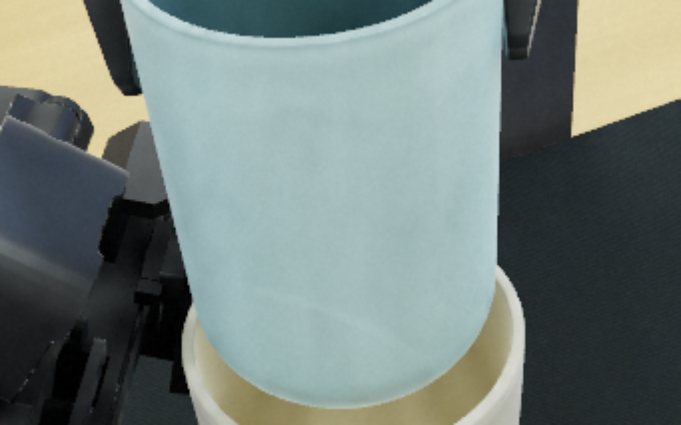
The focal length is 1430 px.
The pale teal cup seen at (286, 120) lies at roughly 24 cm from the camera.
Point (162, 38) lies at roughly 24 cm from the camera.
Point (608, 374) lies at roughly 55 cm from the camera.
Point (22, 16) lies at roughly 202 cm from the camera.
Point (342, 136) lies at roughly 24 cm from the camera.
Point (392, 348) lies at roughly 28 cm from the camera.
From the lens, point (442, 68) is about 24 cm away.
